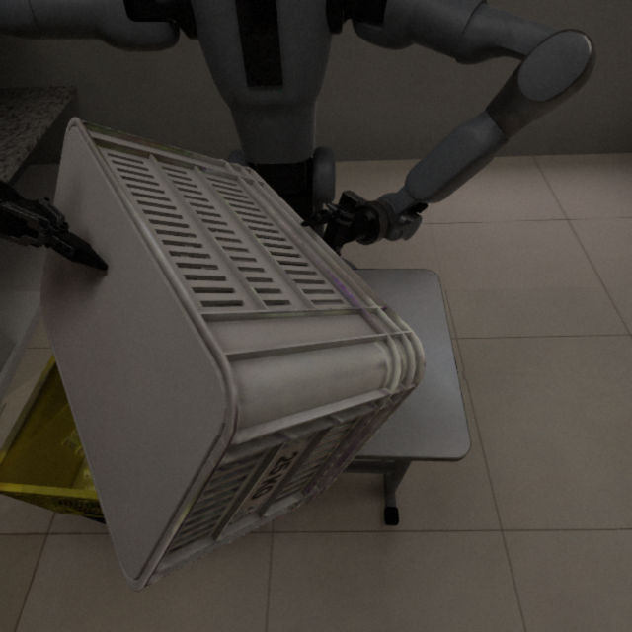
### nearer the camera? pixel x=126, y=426 or the empty white crate at x=275, y=382
the empty white crate at x=275, y=382

### Camera distance of pixel x=455, y=232? Round it.
2.17 metres

### What distance is pixel x=284, y=70 from the camera at? Round it.
0.75 metres

### Is it more than 1.5 metres from the camera to pixel x=354, y=49? True or false?
true

### Out of pixel x=44, y=391 and pixel x=520, y=250, which is closer in?
pixel x=44, y=391

